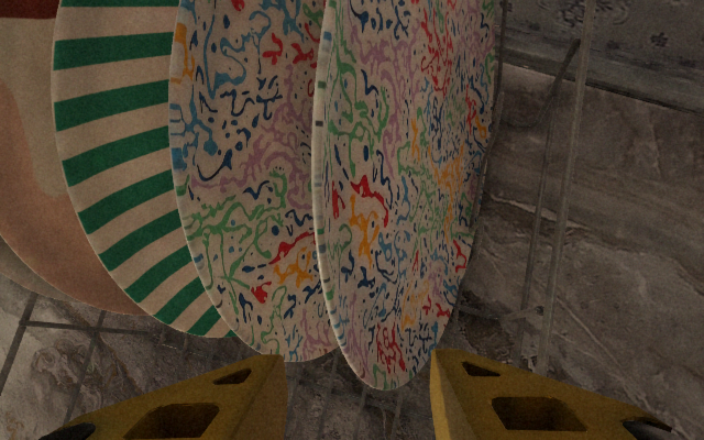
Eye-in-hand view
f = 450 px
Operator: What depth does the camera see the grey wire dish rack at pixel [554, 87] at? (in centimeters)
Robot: 28.3
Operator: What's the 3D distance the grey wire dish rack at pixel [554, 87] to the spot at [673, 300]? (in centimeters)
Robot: 15.9
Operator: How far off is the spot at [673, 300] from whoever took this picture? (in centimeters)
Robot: 29.2
